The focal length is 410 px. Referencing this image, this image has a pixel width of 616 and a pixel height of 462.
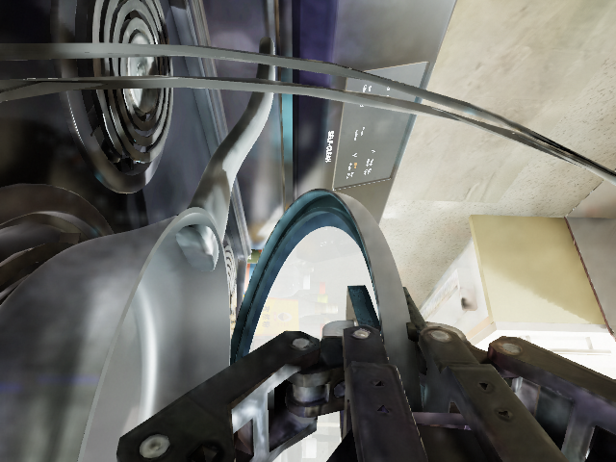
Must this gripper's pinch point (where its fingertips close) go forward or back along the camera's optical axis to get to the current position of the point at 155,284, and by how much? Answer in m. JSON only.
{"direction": "forward", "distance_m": 0.137}

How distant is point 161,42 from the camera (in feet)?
1.115

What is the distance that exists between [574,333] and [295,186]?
660 millimetres

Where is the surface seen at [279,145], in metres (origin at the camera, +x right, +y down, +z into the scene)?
(-0.043, -0.128, 0.625)

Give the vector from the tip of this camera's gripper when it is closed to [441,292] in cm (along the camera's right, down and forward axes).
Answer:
(37.2, 15.1, 107.3)

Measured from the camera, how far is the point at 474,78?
0.651 metres

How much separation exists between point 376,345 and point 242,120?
24.9cm

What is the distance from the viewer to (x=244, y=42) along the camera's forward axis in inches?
18.59

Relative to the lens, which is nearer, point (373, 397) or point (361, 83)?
point (373, 397)

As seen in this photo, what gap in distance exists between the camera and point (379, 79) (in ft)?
0.345

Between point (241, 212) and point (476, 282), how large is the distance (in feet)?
2.212

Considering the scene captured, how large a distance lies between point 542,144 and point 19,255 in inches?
7.92

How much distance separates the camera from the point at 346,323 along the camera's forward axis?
139mm

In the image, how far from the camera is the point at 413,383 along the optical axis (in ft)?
0.403

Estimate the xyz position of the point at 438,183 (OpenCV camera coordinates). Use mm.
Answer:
(279, -102, 889)

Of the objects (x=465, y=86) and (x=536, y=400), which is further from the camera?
(x=465, y=86)

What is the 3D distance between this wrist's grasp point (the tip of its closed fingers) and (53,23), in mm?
217

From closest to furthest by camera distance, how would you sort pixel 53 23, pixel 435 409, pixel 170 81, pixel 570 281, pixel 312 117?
pixel 170 81 < pixel 435 409 < pixel 53 23 < pixel 312 117 < pixel 570 281

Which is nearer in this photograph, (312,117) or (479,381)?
(479,381)

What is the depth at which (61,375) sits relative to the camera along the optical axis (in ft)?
0.420

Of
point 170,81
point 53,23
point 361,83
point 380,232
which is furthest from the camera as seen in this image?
point 361,83

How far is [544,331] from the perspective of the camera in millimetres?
851

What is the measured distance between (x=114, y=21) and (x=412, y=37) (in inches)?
12.66

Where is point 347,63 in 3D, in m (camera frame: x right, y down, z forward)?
(0.045, -0.190, 0.468)

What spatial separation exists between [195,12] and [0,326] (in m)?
0.377

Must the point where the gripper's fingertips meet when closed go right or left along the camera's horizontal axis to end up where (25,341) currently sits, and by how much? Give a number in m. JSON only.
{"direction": "left", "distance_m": 0.124}

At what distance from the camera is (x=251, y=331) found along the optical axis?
0.361 metres
